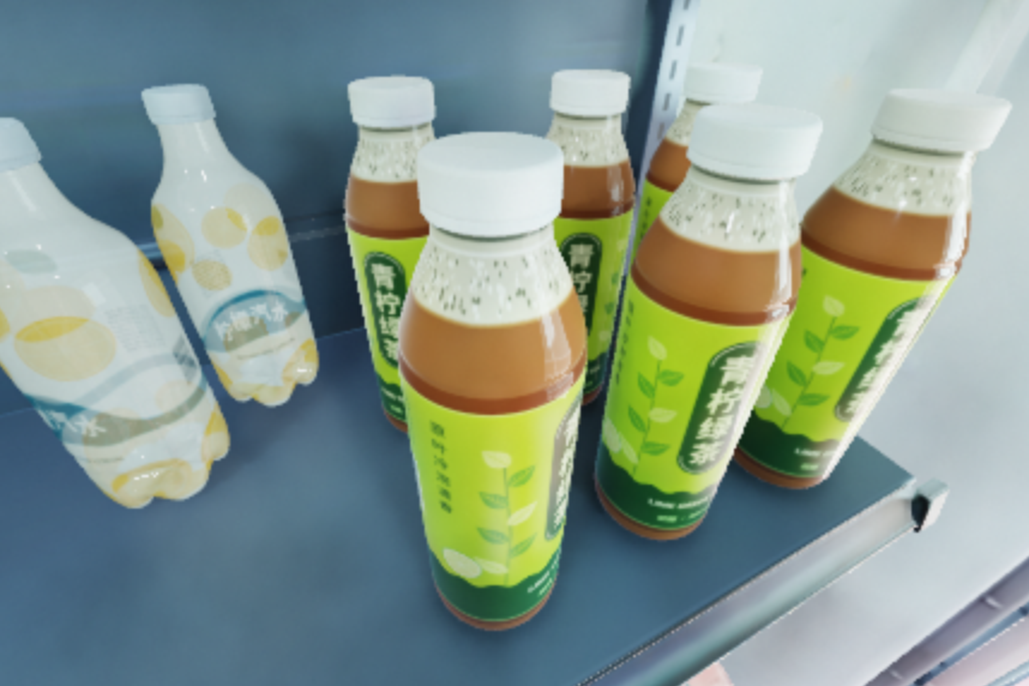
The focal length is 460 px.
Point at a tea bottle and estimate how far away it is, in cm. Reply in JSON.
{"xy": [483, 315], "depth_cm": 12.1}
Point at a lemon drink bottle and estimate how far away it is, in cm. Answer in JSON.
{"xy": [245, 272], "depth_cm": 26.7}
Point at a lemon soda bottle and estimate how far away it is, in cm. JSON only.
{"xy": [130, 394], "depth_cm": 21.7}
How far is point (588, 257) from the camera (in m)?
0.254
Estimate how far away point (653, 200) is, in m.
0.287
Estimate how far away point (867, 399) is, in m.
0.228
